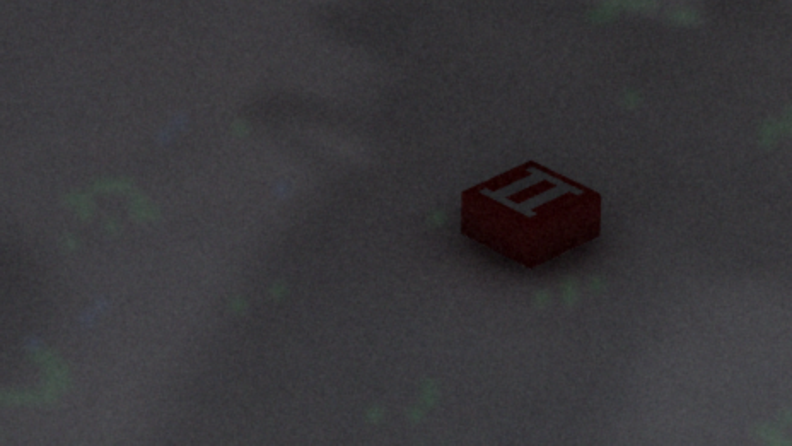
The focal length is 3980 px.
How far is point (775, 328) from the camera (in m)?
0.602
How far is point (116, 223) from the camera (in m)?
0.626
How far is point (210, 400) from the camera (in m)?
0.580
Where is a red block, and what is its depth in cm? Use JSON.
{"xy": [494, 216], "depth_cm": 61.6}
